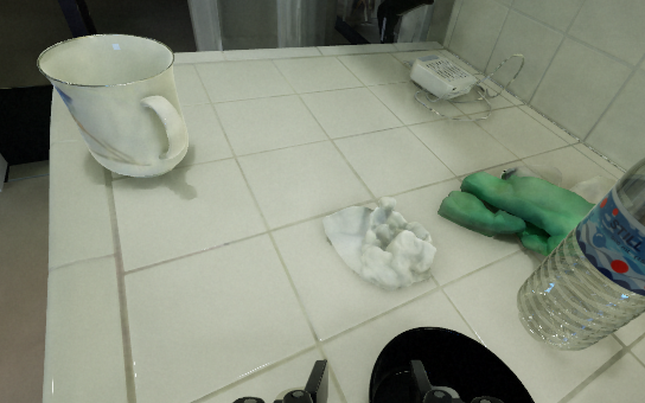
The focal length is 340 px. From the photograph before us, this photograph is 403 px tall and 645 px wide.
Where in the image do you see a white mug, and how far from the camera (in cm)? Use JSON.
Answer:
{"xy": [120, 126], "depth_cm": 29.6}

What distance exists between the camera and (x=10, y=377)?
108.0cm

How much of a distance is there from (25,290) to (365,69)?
1.35m

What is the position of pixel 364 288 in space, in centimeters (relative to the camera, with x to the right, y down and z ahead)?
(3.6, 7.1, 27.4)

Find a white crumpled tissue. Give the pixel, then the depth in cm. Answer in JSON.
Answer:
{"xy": [371, 245], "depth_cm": 29.0}

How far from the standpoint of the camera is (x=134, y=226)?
0.31m

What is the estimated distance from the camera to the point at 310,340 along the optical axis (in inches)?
9.59

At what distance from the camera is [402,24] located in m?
0.77

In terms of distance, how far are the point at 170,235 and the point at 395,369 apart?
209 mm

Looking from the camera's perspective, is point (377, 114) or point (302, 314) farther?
point (377, 114)

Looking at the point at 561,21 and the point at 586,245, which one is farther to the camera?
the point at 561,21

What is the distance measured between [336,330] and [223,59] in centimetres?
44.8

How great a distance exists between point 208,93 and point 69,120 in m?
0.15

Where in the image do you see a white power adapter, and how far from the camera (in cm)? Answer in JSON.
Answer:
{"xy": [438, 82], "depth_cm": 49.4}

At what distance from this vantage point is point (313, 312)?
258 millimetres

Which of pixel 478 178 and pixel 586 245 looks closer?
pixel 586 245

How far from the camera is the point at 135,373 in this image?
22.8cm

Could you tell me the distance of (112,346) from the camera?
23.9cm

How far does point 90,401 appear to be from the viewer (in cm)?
21.5

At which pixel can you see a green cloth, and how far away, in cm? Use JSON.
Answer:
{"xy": [516, 187], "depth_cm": 32.4}

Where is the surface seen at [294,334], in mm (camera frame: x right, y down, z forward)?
(-17, 95, 246)
